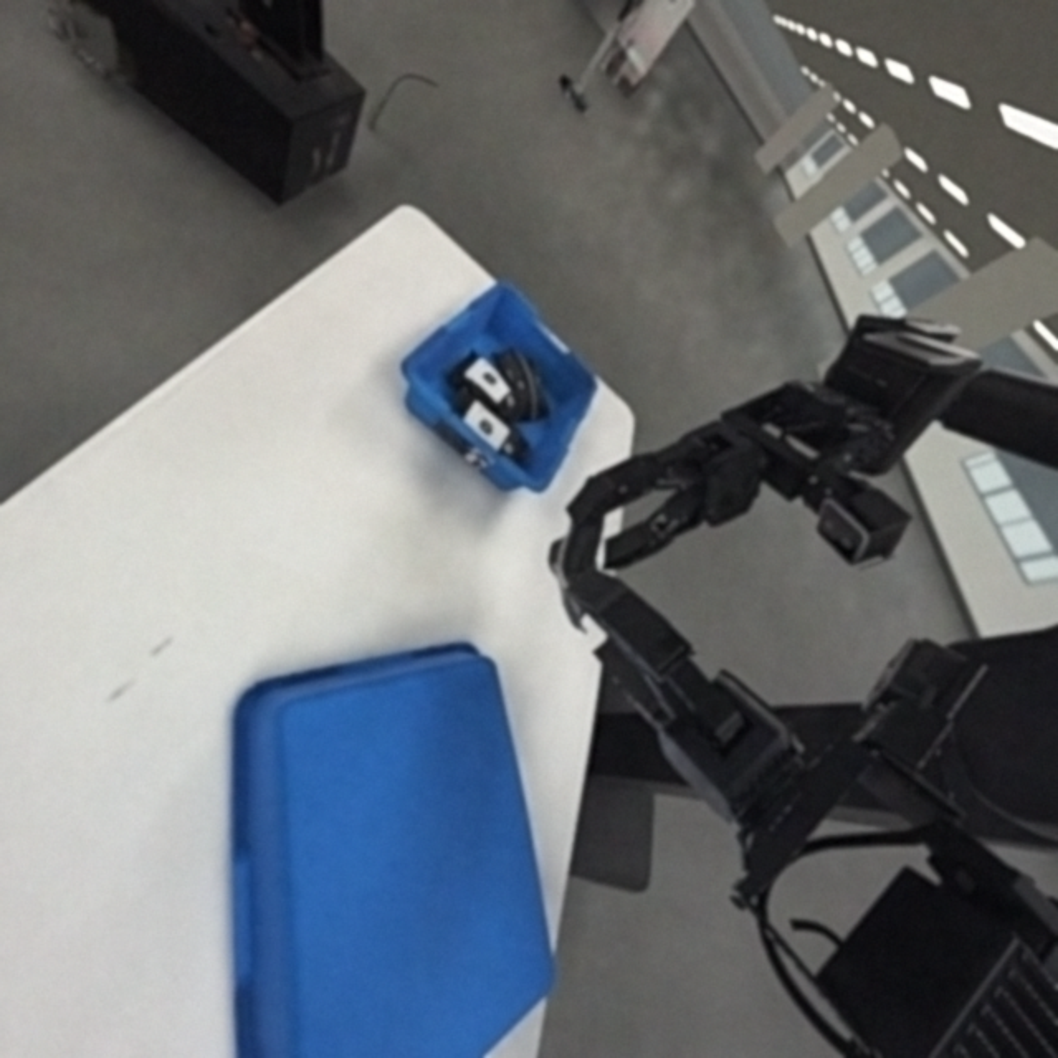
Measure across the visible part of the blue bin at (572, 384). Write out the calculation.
Physical span: about 24.0 cm
Opposite edges: (439, 327), (566, 455)
Span in pixels = sqrt((566 - 439)^2 + (455 - 327)^2) = 180 px
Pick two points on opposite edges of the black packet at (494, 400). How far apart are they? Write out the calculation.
Physical span: about 12.5 cm
Opposite edges: (457, 363), (517, 423)
Span in pixels = sqrt((517 - 457)^2 + (423 - 363)^2) = 85 px
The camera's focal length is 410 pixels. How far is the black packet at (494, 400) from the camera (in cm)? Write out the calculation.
Distance from the camera = focal length * physical span / span in pixels = 410 * 12.5 / 85 = 60.3 cm
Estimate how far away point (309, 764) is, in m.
0.289
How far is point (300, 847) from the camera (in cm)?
27.0
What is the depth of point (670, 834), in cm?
153.7
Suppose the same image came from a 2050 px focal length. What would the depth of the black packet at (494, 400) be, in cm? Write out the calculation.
Distance from the camera = focal length * physical span / span in pixels = 2050 * 12.5 / 85 = 301.5 cm
